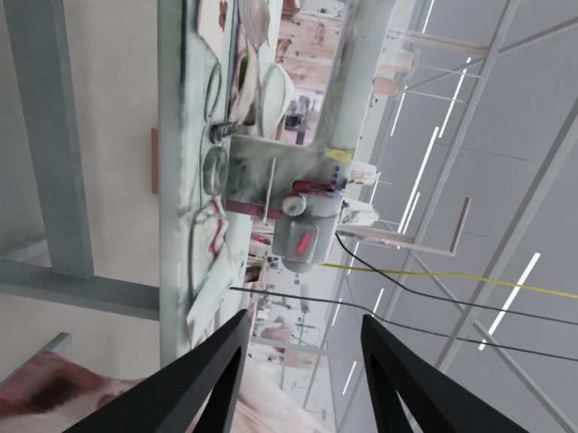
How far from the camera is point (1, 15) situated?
2.214ft

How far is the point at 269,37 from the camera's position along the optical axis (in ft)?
1.762

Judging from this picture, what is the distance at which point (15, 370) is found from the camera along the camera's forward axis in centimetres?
89.5

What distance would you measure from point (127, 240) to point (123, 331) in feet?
2.056

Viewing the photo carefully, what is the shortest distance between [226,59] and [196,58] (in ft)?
0.293

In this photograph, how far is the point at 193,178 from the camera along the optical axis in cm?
28.4

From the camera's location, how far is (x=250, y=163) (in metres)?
0.410

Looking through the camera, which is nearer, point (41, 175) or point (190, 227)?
point (190, 227)

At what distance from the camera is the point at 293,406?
1.768 feet

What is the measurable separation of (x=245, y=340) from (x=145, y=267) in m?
1.861

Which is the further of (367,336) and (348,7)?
(348,7)

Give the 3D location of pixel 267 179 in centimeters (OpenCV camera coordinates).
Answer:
(-3.8, -6.5, 41.8)

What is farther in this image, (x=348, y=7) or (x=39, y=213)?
(x=39, y=213)

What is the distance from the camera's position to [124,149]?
49.08 inches

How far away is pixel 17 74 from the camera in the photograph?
0.551 meters

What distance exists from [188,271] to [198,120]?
0.195 m

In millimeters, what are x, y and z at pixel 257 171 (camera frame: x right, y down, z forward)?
(-56, -79, 414)
